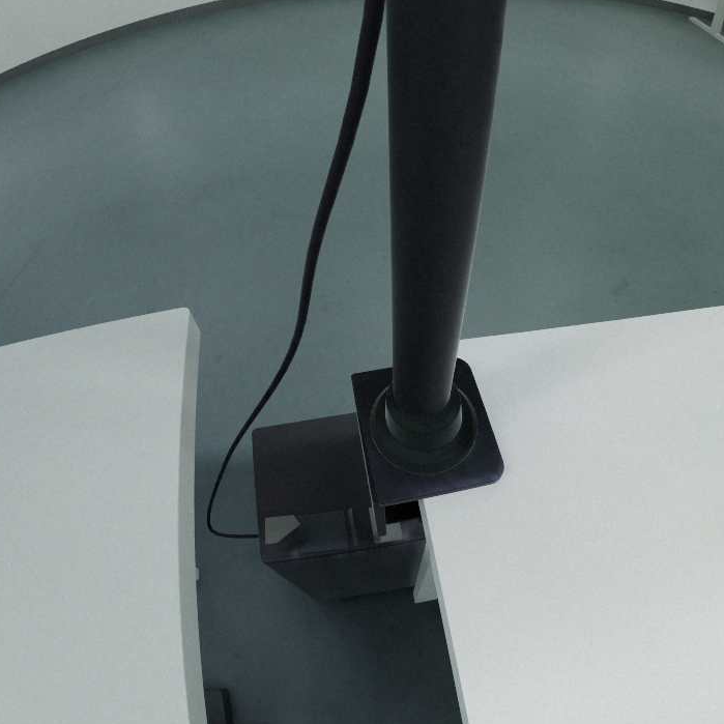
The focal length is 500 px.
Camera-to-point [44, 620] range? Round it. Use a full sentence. The distance from the camera to point [44, 620] is 0.21 m.
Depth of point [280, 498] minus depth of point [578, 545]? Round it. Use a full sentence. Subtracting the depth of point [578, 545] from that of point [280, 498] gives 0.36 m.
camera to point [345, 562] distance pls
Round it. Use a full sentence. From the viewpoint of this photo, point [345, 562] is 0.60 m away.
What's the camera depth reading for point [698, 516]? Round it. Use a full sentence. Seen from the camera, point [698, 516] lies at a depth of 0.22 m.
